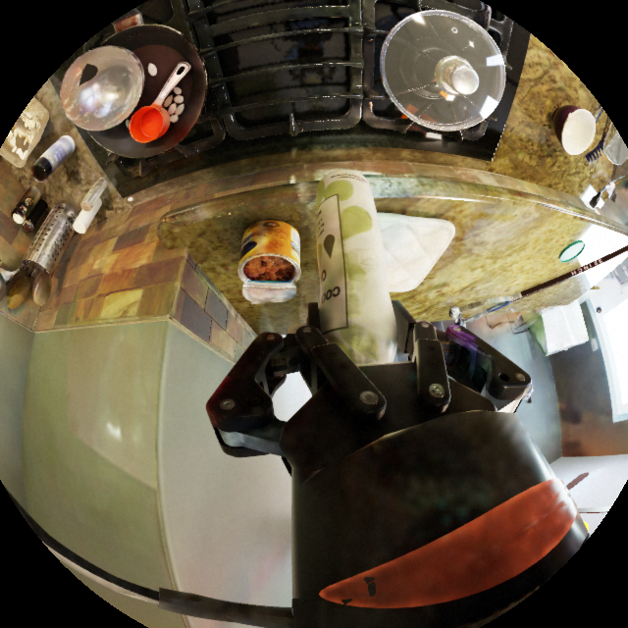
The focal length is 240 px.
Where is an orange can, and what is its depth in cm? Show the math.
Location: (279, 240)
Opposite edges: (239, 262), (300, 260)
Size in the image = sqrt((300 - 239)**2 + (262 - 260)**2) = 61 px
Real size ~ 7.7 cm
Distance from the camera = focal length * real size / size in the image = 240 * 7.7 / 61 = 30.3 cm
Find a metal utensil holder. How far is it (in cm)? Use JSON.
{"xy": [48, 258], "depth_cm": 30.1}
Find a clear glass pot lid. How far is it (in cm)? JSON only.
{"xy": [418, 60], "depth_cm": 15.7}
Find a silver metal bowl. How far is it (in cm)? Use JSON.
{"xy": [124, 115], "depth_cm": 17.1}
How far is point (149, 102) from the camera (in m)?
0.191
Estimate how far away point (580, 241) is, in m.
0.295
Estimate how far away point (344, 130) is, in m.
0.326
